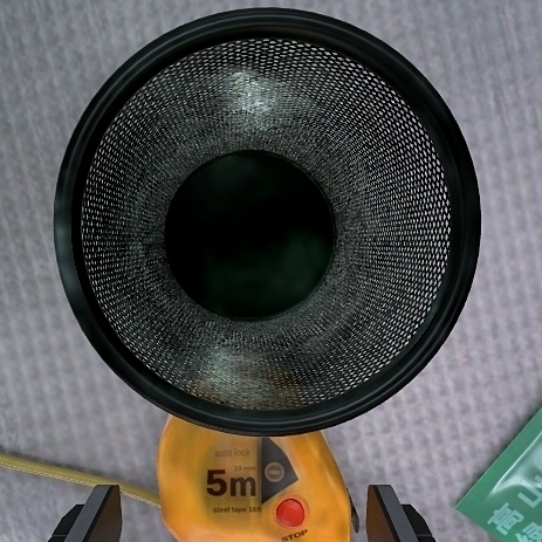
please estimate depth for the black mesh pen holder seen at 263,208
Measure in cm.
Answer: 15.8 cm.
Looking at the black mesh pen holder seen at 263,208, how wide is it in cm?
Answer: 8.4 cm.
